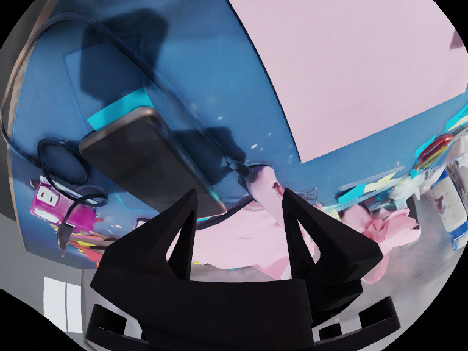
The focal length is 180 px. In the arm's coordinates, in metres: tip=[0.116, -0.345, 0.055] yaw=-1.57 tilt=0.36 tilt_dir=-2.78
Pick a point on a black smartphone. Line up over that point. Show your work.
Black smartphone: at (160, 169)
Spot straight below the gripper: (232, 149)
Offset right in the image ≈ -0.060 m
Offset up in the image ≈ 0.000 m
Image right, in the arm's axes = (cos(yaw), sin(yaw)) = (cos(-1.57), sin(-1.57)) = (0.001, -1.000)
Image up, in the arm's axes = (-sin(yaw), cos(yaw)) = (1.000, 0.001)
Move = offset right × image right + offset up × image up = -0.060 × (0.001, -1.000) + 0.000 × (1.000, 0.001) = (0.000, 0.060) m
New position = tip + move = (0.116, -0.345) + (0.000, 0.060) = (0.116, -0.285) m
Distance to move = √(0.000² + 0.060²) = 0.060 m
Lined up already (within 0.02 m)? 0.060 ≥ 0.02, so no
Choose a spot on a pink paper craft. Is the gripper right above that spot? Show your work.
Pink paper craft: at (390, 230)
Spot straight below the gripper: (232, 149)
Offset right in the image ≈ 0.299 m
Offset up in the image ≈ -0.158 m
Image right, in the arm's axes = (cos(yaw), sin(yaw)) = (cos(-1.57), sin(-1.57)) = (0.001, -1.000)
Image up, in the arm's axes = (-sin(yaw), cos(yaw)) = (1.000, 0.001)
Move = offset right × image right + offset up × image up = 0.299 × (0.001, -1.000) + (-0.158) × (1.000, 0.001) = (-0.158, -0.299) m
New position = tip + move = (0.116, -0.345) + (-0.158, -0.299) = (-0.042, -0.644) m
Distance to move = √((-0.158)² + (-0.299)²) = 0.338 m
Lined up (within 0.02 m)? 0.338 ≥ 0.02, so no
